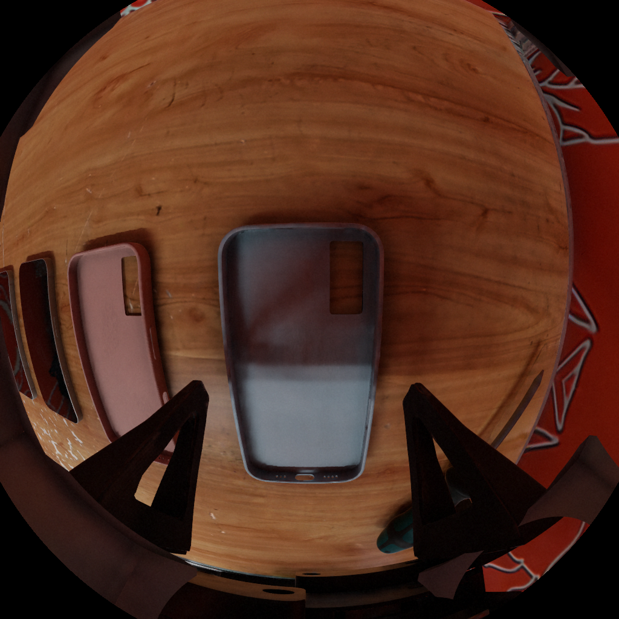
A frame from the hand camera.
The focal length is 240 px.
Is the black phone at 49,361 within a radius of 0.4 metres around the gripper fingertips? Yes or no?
yes
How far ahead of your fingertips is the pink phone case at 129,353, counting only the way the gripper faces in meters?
around 0.023 metres
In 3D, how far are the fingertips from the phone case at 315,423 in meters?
around 0.040 metres
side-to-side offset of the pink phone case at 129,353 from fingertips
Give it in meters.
left by 0.111 metres
